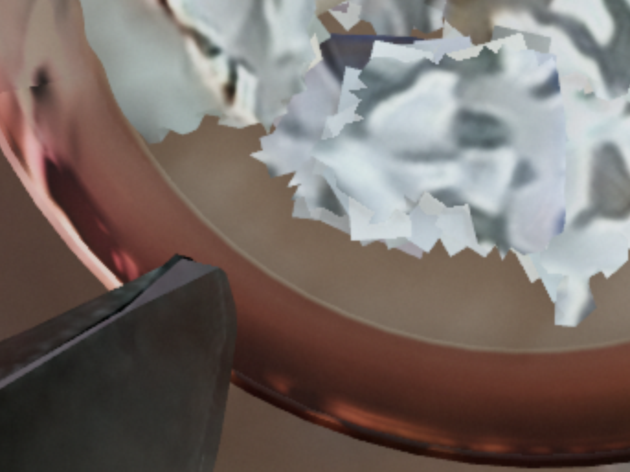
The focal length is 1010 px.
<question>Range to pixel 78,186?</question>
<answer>Looking through the camera, pixel 78,186 is about 26.4 centimeters away.</answer>
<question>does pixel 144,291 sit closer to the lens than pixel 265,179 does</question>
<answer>Yes</answer>
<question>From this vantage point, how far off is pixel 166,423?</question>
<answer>From the viewpoint of this photo, pixel 166,423 is 9.5 centimeters away.</answer>
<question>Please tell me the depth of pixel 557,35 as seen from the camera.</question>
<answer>Pixel 557,35 lies at roughly 28.3 centimeters from the camera.</answer>
